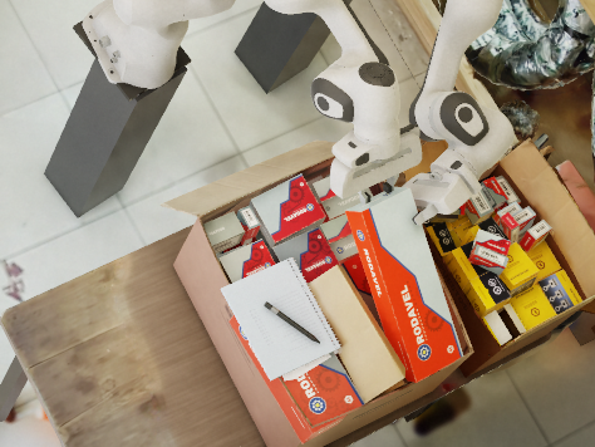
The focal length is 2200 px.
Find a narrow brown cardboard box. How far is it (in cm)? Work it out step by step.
Pixel: (373, 367)
Edges: (339, 344), (376, 321)
Size in pixels = √((376 - 339)² + (344 - 321)²) = 44 px
Physical size ≈ 8.5 cm
Depth = focal length · physical size / size in pixels = 2200 · 8.5 / 44 = 425.0 cm
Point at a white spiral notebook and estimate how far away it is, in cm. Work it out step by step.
Pixel: (278, 339)
Edges: (256, 272), (310, 370)
Size in pixels = √((310 - 256)² + (370 - 272)²) = 112 px
Physical size ≈ 22.0 cm
Depth = focal length · physical size / size in pixels = 2200 · 22.0 / 112 = 432.1 cm
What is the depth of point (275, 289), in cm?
432.9
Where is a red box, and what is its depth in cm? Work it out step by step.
Pixel: (328, 387)
Edges: (298, 404), (347, 375)
Size in pixels = √((347 - 298)² + (404 - 375)²) = 57 px
Physical size ≈ 11.7 cm
Depth = focal length · physical size / size in pixels = 2200 · 11.7 / 57 = 451.6 cm
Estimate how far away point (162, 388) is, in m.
4.500
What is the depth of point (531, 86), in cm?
559.5
